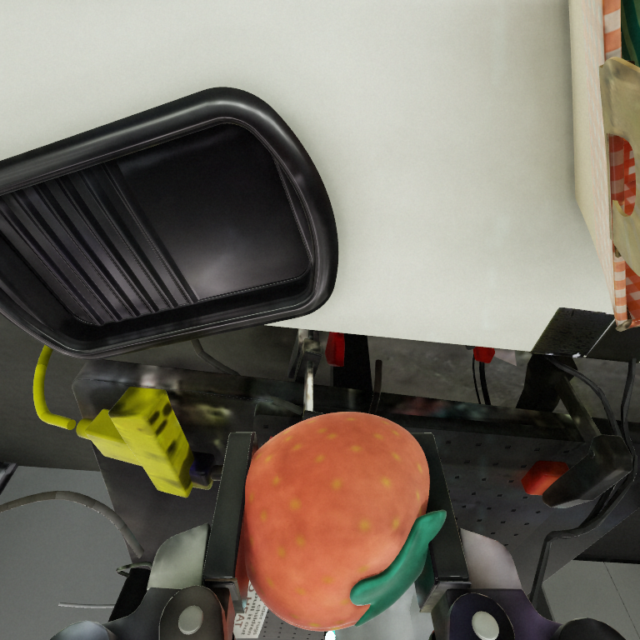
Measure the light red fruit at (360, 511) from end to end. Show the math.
Actual size ≈ 4.5 cm
Endpoints: (245, 555), (429, 486)
Size in the image = √((429 − 245)² + (555 − 486)²) = 197 px
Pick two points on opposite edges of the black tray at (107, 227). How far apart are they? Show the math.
Actual size ≈ 15.6 cm
Endpoints: (135, 114), (183, 341)
Size in the image = √((183 − 135)² + (341 − 114)²) = 232 px
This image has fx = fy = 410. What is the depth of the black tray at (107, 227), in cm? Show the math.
Distance from the camera = focal length × actual size / size in the image = 410 × 15.6 / 232 = 27.6 cm
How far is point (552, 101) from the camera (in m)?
0.23
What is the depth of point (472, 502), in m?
0.41
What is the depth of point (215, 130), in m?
0.24
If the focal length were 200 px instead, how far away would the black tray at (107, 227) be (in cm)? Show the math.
Distance from the camera = focal length × actual size / size in the image = 200 × 15.6 / 232 = 13.4 cm
